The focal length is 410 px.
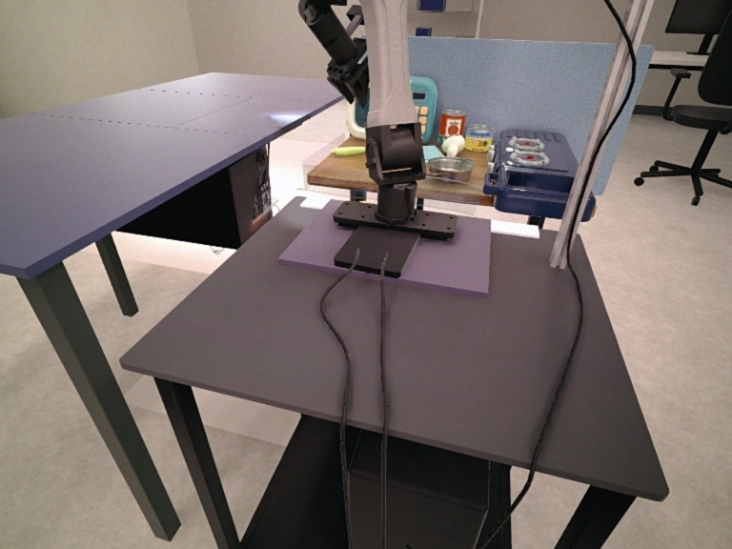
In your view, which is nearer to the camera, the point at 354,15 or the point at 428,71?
the point at 354,15

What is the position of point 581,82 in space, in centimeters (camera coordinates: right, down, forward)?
(53.8, -47.8, 102.6)

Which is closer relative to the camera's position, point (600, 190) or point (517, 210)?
point (517, 210)

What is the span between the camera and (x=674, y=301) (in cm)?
169.0

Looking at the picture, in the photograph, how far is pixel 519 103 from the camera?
3.566 ft

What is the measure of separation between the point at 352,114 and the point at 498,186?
52.6 cm

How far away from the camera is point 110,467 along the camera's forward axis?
1.05m

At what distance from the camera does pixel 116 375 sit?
1307mm

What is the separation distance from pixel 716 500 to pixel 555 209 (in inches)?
34.98

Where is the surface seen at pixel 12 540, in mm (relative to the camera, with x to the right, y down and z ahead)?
(-775, 584, 903)

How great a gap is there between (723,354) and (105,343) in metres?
2.15

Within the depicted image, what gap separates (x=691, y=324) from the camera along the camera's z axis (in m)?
1.57

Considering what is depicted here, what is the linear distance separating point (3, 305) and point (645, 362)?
93.07 inches

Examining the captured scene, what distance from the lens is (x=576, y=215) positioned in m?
0.56

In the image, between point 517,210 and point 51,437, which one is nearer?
point 517,210

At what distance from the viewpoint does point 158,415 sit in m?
1.18

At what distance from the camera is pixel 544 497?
1005mm
